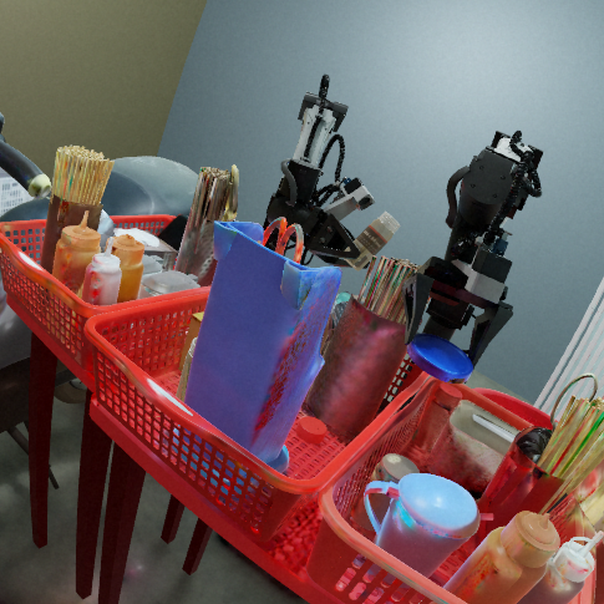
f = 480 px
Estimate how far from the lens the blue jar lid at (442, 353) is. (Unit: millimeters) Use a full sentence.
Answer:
The range from the camera to the blue jar lid at (442, 353) is 526 mm.
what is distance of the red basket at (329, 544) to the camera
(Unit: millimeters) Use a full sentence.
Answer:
The estimated depth of the red basket at (329, 544) from the camera is 405 mm.
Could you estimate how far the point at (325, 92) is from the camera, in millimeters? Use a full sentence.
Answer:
The camera sees the point at (325, 92) at a depth of 882 mm.
